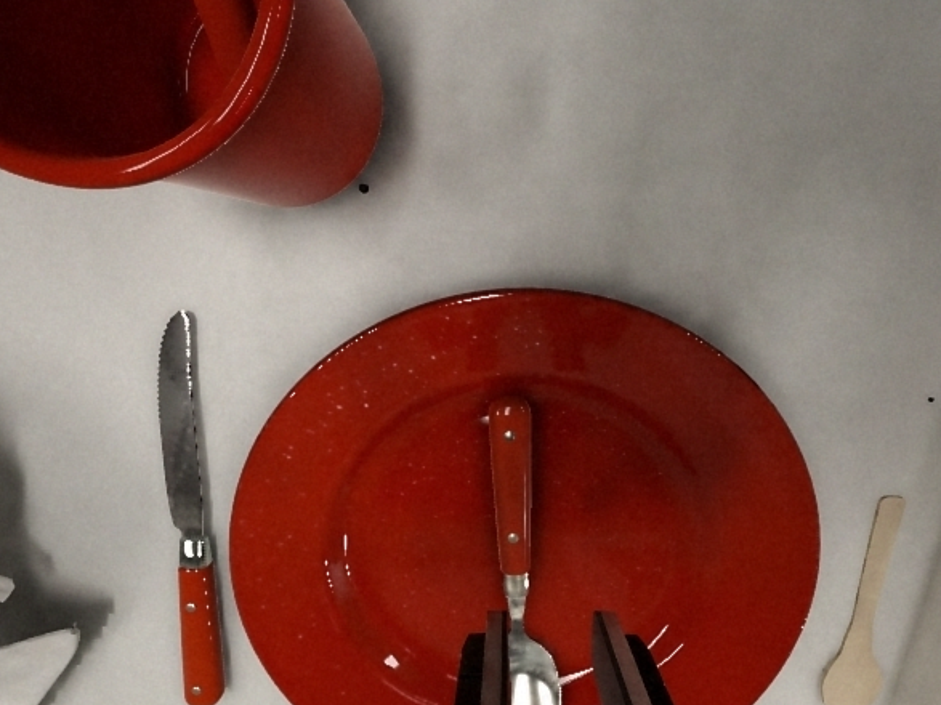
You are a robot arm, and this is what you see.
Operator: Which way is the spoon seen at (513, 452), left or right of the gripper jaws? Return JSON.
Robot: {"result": "left"}
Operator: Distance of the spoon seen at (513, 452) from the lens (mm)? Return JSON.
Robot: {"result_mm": 159}
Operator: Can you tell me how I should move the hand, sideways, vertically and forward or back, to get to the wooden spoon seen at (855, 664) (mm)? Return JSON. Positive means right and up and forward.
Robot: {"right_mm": 174, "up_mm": -83, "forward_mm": 73}
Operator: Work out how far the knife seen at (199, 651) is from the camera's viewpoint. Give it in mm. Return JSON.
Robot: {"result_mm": 184}
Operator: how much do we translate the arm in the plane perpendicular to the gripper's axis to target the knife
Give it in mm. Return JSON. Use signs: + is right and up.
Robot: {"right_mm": -167, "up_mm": -65}
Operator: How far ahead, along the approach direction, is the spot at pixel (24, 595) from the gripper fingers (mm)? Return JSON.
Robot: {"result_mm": 68}
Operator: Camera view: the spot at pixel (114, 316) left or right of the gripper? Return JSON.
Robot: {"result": "left"}
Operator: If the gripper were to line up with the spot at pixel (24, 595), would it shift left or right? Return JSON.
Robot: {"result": "left"}
